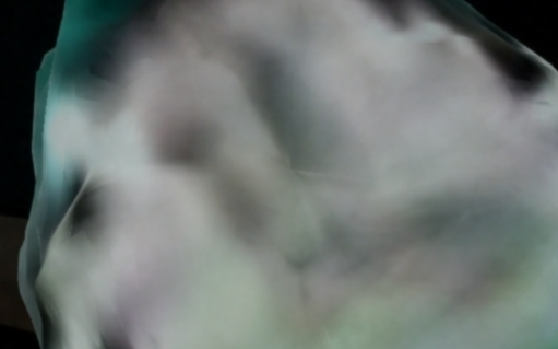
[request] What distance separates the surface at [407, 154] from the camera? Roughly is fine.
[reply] Approx. 68cm.
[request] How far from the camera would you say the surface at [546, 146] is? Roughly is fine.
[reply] Approx. 68cm.
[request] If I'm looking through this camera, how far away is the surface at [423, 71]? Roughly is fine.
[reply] Approx. 67cm.
